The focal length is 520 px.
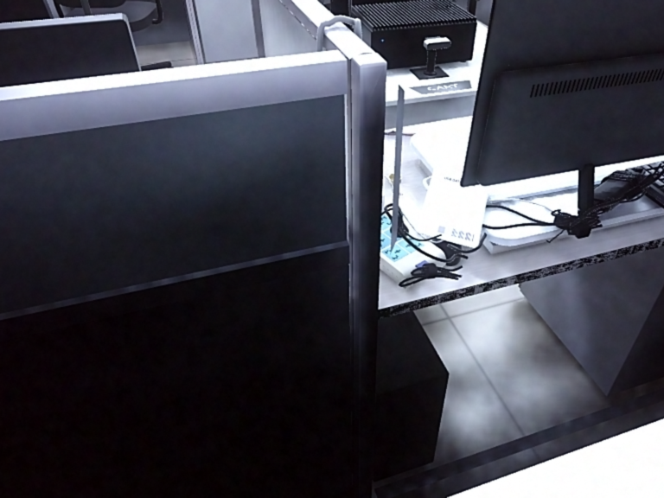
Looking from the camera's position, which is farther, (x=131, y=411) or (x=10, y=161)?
(x=131, y=411)

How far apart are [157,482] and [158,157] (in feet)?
2.186

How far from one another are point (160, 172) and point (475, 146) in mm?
496

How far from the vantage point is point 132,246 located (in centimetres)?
67.6

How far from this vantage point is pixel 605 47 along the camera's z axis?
0.787 m

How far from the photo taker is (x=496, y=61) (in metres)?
0.757

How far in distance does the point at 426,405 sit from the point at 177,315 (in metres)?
0.718

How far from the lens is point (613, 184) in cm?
97.9

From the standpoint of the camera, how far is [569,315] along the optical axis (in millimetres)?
1631

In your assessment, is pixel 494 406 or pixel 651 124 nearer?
pixel 651 124

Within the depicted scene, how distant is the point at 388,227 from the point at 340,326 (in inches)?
9.22

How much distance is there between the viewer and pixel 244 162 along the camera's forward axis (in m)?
0.647

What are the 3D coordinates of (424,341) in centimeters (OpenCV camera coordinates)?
(22.7, 22.5, 126.7)

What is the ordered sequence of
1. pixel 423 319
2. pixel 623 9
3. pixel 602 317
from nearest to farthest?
pixel 623 9 < pixel 602 317 < pixel 423 319

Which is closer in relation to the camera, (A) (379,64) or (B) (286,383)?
(A) (379,64)

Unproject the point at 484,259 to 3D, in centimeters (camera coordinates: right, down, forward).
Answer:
(28.7, 2.0, 97.0)

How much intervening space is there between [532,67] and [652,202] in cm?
43.7

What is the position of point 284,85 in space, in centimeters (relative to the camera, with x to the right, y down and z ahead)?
(-5.2, -18.3, 58.9)

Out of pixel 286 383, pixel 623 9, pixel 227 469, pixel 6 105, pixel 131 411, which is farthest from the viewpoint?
pixel 227 469

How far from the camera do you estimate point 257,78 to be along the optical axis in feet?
1.888

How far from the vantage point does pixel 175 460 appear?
963 mm

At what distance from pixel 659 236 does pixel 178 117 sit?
92.7 cm

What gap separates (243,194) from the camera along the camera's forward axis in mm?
674
